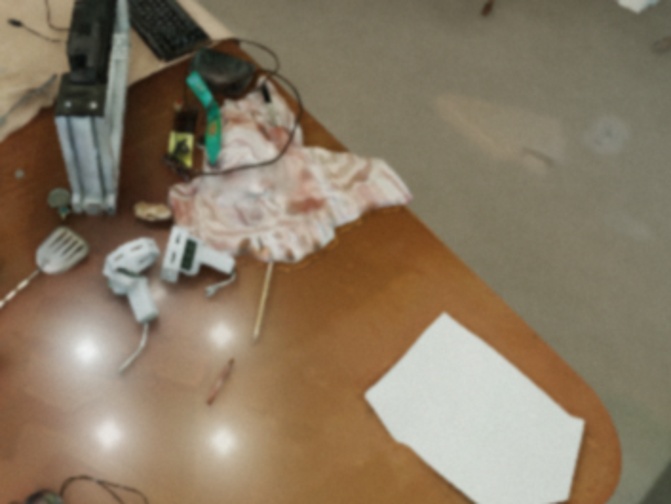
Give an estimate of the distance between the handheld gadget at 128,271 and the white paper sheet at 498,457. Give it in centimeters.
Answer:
61
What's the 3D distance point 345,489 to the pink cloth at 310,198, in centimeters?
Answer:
48
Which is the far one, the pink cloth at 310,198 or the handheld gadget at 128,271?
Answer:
pink cloth
